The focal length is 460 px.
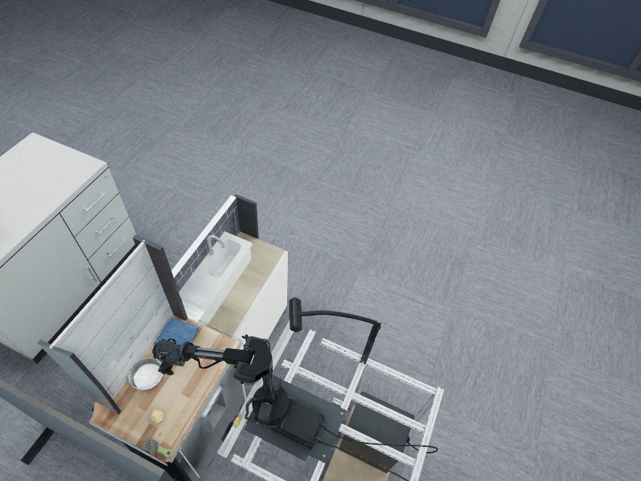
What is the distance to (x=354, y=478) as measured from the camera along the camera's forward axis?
1755mm

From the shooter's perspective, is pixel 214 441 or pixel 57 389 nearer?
pixel 214 441

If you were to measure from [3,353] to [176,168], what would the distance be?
1304 millimetres

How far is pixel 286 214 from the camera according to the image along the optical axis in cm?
261.9

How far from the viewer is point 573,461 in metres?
1.930

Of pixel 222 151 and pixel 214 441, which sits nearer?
pixel 214 441

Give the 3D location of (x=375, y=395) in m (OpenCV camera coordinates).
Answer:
(0.245, 0.685, 2.037)

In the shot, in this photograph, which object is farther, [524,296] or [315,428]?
[524,296]

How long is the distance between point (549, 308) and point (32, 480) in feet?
7.941

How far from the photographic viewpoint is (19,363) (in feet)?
6.613

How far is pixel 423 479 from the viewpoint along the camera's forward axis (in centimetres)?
185.0

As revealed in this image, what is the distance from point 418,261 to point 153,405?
61.54 inches

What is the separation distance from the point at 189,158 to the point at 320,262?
1093mm

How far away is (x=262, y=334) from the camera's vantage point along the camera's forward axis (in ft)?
6.530

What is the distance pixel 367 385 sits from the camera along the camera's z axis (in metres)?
2.062

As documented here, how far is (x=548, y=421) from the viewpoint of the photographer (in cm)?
202.2

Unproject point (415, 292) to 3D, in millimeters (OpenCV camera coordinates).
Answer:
(487, 265, 2370)
